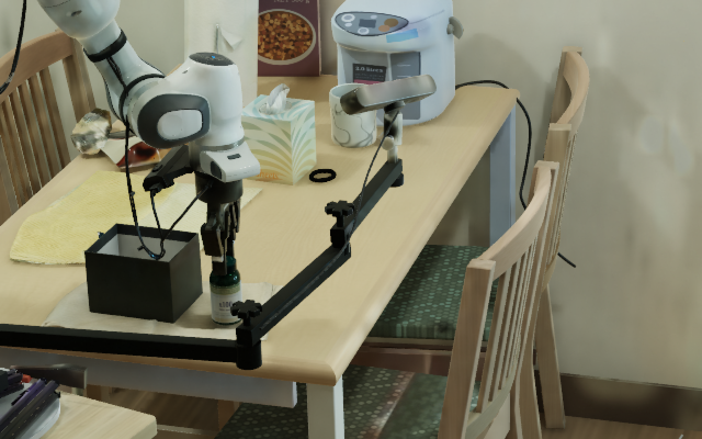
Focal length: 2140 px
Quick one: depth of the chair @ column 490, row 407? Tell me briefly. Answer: 3.67 m or so.
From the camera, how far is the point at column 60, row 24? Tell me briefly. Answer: About 3.12 m from the camera.
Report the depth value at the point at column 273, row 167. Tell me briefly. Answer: Roughly 3.99 m.
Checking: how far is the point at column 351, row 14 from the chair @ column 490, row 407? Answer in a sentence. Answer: It's about 0.91 m.
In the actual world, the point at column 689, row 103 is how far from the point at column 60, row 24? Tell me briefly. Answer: Close to 1.69 m.
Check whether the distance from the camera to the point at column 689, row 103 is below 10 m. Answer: yes
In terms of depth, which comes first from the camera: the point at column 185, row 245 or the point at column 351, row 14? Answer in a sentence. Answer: That's the point at column 185, row 245.
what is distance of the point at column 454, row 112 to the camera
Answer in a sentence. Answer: The depth is 4.32 m.
